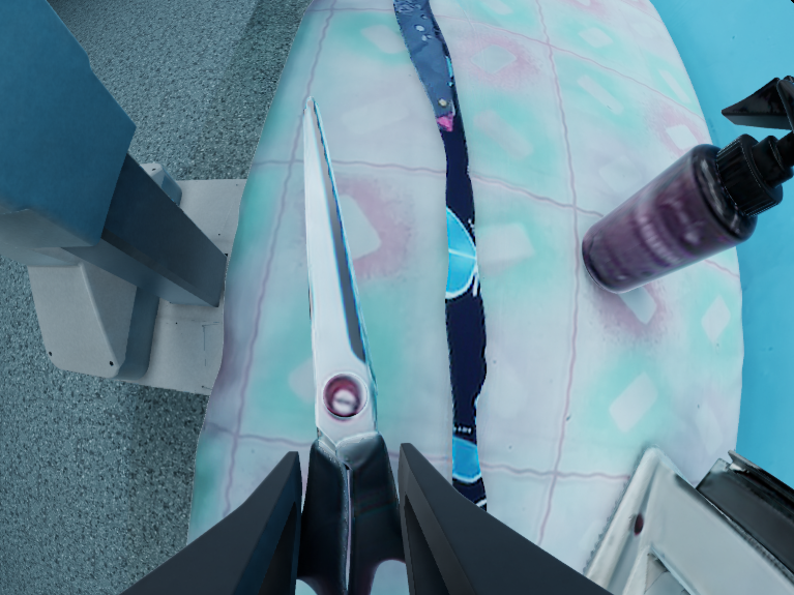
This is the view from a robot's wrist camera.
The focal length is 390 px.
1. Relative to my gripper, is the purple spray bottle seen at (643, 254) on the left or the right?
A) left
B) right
B) right
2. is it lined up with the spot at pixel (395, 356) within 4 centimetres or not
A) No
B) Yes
B) Yes
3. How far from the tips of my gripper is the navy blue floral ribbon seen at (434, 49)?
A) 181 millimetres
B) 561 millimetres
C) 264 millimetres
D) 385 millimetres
C) 264 millimetres
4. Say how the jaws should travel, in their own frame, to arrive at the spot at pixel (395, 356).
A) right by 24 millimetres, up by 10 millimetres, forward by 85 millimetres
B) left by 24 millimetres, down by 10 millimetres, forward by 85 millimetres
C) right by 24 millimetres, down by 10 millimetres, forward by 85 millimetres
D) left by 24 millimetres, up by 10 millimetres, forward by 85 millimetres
C) right by 24 millimetres, down by 10 millimetres, forward by 85 millimetres
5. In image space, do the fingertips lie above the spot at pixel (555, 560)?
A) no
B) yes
B) yes
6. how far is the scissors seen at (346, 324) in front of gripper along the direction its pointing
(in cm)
1.4 centimetres
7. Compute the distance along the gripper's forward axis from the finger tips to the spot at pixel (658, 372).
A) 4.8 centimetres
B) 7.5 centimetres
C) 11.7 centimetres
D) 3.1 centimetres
B) 7.5 centimetres
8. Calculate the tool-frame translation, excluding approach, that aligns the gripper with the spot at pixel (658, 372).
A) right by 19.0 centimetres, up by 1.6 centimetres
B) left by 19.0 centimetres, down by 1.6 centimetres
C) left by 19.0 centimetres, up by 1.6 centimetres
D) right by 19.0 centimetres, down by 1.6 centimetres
D) right by 19.0 centimetres, down by 1.6 centimetres
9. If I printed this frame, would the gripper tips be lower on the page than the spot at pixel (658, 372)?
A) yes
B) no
A) yes
